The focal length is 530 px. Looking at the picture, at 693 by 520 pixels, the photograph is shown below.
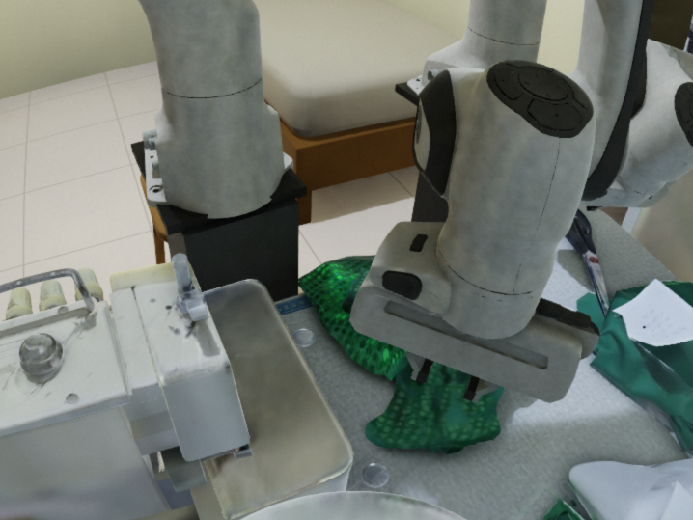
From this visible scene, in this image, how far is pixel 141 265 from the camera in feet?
5.64

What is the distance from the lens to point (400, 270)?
38.3 cm

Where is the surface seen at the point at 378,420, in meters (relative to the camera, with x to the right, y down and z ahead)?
(0.036, 0.160, 0.517)

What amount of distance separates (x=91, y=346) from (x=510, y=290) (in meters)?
0.28

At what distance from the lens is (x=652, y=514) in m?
0.41

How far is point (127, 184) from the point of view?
206.5 centimetres

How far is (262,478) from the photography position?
0.36 metres

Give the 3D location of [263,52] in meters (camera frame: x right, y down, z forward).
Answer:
(-0.290, -0.772, 1.840)

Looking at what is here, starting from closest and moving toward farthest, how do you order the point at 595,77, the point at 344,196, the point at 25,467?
the point at 25,467
the point at 595,77
the point at 344,196

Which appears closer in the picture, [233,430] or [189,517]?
[233,430]

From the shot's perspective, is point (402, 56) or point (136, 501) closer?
point (136, 501)

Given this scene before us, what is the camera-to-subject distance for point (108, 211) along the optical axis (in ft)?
6.32

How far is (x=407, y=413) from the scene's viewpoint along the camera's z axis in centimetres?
52.1

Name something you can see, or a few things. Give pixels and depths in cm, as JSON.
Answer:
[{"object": "overlock machine", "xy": [22, 455], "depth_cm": 27.3}, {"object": "white paper slip", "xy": [664, 320], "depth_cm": 56.0}, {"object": "white scrap material", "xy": [660, 487], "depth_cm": 43.2}]

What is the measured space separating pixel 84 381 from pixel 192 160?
30.8cm

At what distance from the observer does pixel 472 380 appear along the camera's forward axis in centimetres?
47.4

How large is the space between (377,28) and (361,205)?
30.22 inches

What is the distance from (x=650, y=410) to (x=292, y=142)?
1.43m
